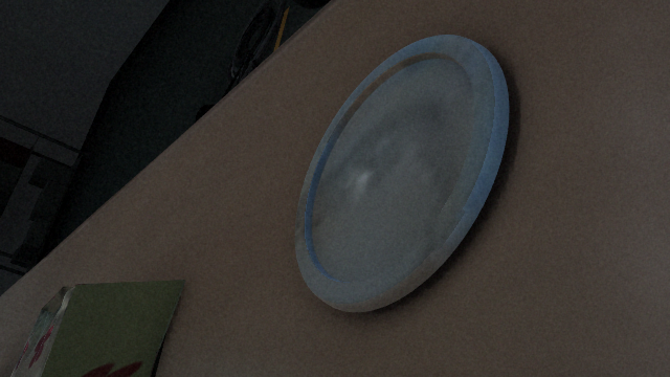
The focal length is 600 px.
Operator: Can you tell how far the surface at column 501, row 224 is from the camera (centimeters)? Answer in JSON.
Robot: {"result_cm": 11.2}
Operator: Tell which is farther away: the surface at column 101, row 261 or the surface at column 25, row 369. Answer in JSON.
Robot: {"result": "surface at column 101, row 261"}
Operator: Need to know the nearer one: the surface at column 668, row 362 or the surface at column 342, row 238. Answer in JSON.
Robot: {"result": "surface at column 668, row 362"}
Operator: i need the depth for the surface at column 507, row 251
Use centimeters. Answer in JSON.
Robot: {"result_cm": 10.8}
Operator: what is distance of the surface at column 382, row 329 to the camera
Use centimeters. Answer in JSON.
Robot: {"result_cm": 12.7}
Operator: How far is the surface at column 25, row 369 located from the surface at column 382, row 329 (centimeters)? Answer in JSON.
Robot: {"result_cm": 16.9}
